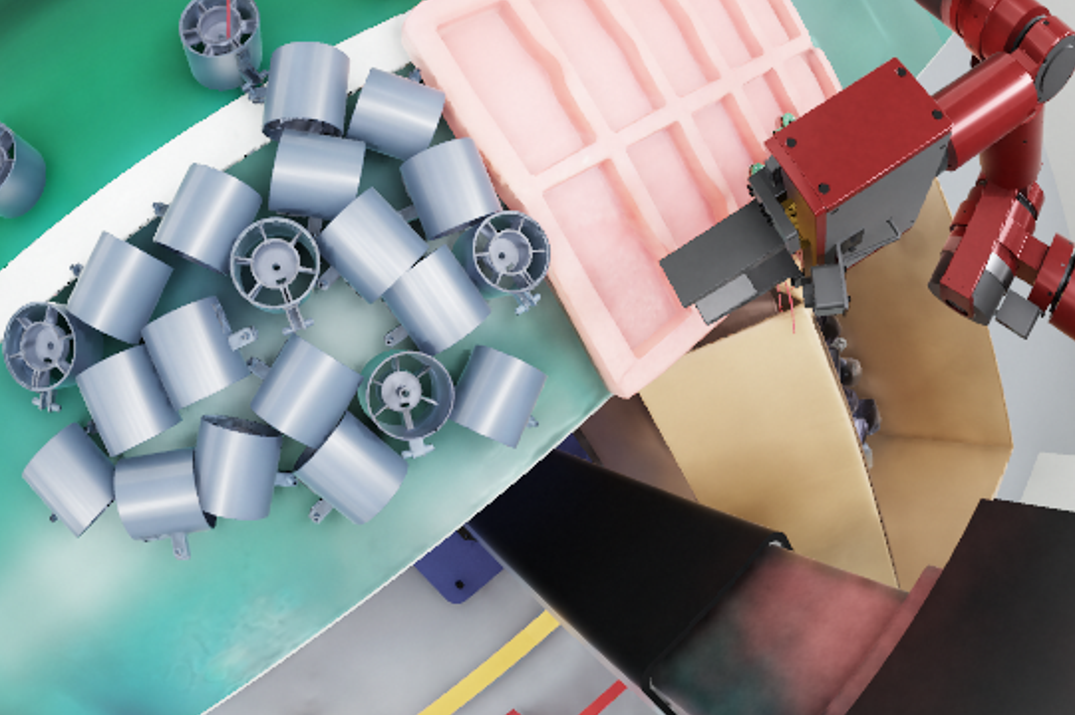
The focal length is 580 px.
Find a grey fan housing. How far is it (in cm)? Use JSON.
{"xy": [434, 312], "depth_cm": 34.5}
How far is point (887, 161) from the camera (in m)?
0.202
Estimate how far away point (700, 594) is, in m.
0.383
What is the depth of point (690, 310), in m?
0.437
